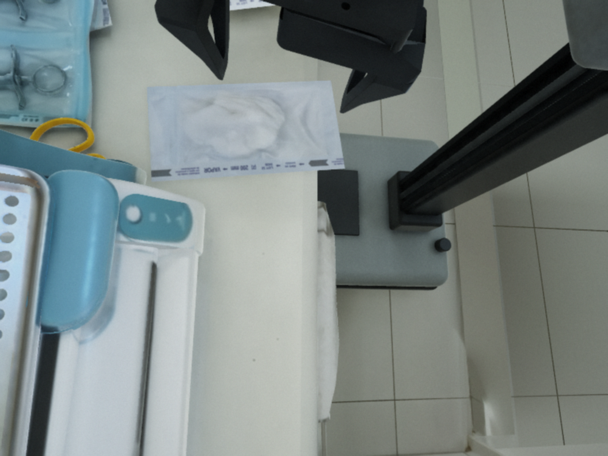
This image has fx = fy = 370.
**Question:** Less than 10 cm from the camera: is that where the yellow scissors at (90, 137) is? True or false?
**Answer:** false

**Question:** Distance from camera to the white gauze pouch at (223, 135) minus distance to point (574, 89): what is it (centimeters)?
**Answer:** -15.3

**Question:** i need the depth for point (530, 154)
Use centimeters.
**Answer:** 61.8

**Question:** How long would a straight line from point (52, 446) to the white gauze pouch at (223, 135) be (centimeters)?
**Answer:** 25.5

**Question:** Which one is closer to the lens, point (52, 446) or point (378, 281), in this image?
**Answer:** point (52, 446)

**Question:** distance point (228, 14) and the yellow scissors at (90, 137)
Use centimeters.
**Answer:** 17.5

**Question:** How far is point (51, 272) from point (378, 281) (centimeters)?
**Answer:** 94.4

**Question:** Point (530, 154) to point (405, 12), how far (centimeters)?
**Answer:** 57.0

